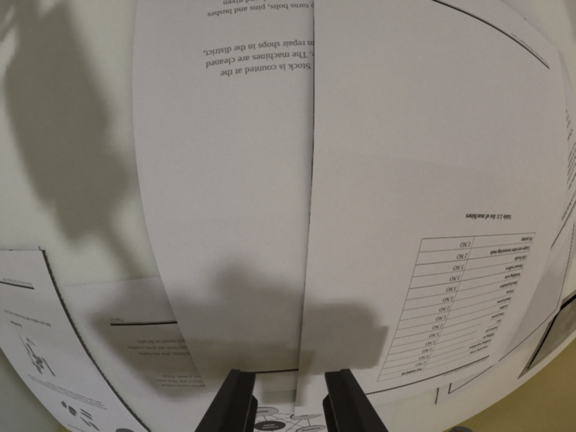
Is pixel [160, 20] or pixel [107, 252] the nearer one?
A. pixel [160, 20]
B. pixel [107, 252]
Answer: A
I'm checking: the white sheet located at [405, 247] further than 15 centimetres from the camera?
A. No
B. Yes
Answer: A
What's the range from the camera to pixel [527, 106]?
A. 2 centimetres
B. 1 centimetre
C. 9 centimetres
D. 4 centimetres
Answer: C
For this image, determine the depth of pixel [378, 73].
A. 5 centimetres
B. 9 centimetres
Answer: B
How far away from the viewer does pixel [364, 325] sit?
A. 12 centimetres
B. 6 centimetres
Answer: A
